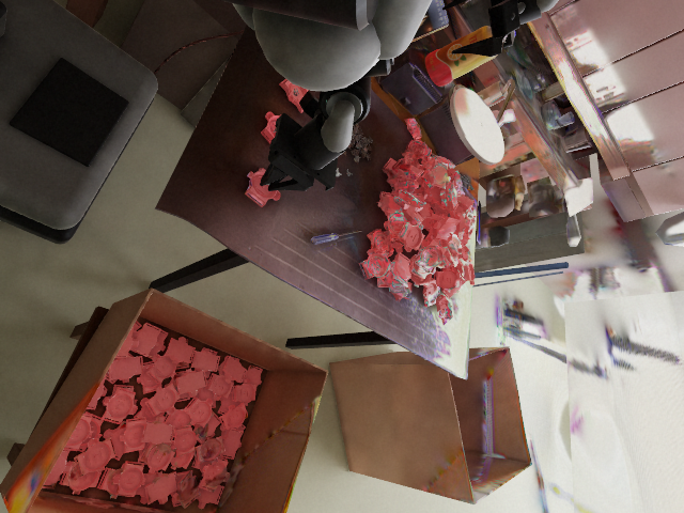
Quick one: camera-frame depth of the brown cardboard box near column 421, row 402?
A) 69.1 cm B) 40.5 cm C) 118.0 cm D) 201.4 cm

C)

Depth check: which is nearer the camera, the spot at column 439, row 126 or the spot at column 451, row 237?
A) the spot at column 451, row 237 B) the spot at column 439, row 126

A)

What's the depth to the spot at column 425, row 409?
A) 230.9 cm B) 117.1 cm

B)

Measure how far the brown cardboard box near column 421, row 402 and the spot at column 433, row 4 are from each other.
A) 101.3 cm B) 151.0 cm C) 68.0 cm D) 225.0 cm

A)

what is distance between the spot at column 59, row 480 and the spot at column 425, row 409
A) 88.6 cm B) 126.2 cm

A)

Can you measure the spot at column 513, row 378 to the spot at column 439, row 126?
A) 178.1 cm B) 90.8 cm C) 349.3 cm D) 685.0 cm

B)

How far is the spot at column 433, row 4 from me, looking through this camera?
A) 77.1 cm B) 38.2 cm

A)

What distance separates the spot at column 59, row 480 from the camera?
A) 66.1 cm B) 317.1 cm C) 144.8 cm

A)

